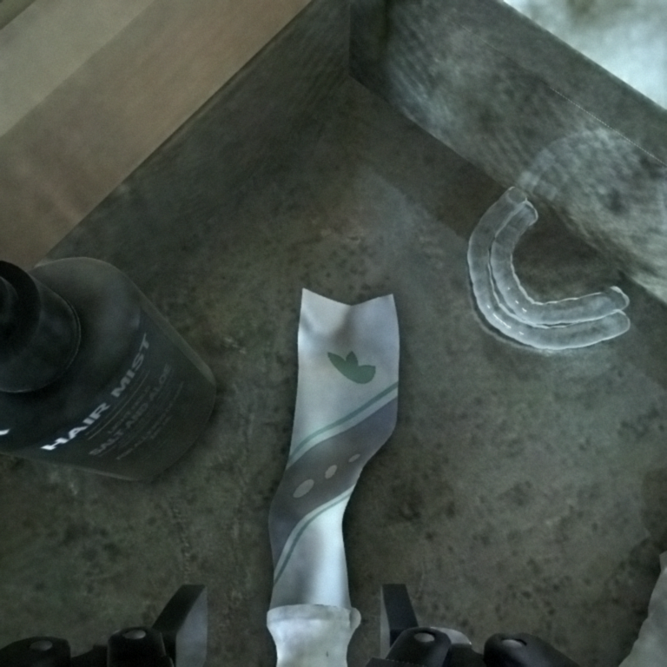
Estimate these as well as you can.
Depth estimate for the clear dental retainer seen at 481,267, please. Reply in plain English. The depth is 29.3 cm.
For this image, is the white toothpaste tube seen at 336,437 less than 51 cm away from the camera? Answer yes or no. Yes
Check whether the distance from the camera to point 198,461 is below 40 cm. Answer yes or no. Yes
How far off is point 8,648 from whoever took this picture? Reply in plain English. The depth is 13.8 cm.
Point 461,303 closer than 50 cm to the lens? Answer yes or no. Yes
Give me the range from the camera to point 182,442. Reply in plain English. I'd say 26.5 cm.
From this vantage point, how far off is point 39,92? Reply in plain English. About 17.6 cm from the camera.
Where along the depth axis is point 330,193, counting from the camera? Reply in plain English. Depth: 31.6 cm.
